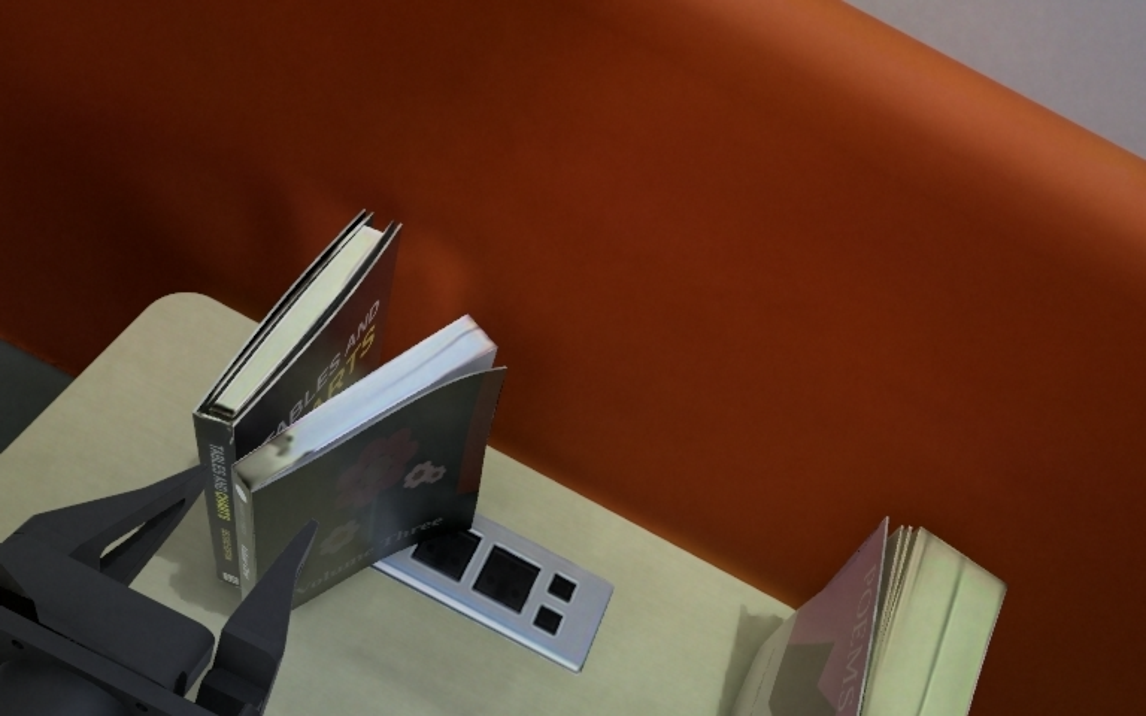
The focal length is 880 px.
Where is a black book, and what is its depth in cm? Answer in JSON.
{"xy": [434, 427], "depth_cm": 46.9}
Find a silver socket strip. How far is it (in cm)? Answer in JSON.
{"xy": [455, 569], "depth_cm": 59.0}
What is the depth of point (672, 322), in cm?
49.0
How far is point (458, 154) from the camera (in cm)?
46.1
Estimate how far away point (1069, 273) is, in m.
0.371
